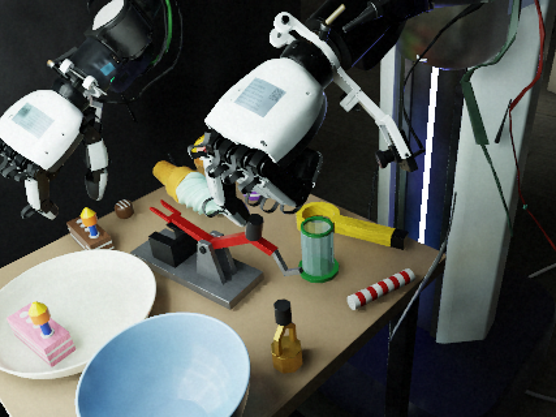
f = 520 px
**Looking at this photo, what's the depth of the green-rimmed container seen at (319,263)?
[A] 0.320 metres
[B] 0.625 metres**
[B]

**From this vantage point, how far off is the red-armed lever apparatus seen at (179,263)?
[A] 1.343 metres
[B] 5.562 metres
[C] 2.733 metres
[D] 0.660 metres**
[D]

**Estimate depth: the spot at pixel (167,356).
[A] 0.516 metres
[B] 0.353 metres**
[A]

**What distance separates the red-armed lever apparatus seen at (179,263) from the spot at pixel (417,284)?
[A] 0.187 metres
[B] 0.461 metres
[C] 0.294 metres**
[C]

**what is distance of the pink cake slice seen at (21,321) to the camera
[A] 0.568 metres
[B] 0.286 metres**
[A]

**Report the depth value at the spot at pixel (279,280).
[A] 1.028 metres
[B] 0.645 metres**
[B]

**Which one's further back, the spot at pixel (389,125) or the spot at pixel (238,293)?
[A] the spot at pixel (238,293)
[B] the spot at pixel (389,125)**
[A]

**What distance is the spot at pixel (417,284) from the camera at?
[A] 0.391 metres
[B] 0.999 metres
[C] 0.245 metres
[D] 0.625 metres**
[D]

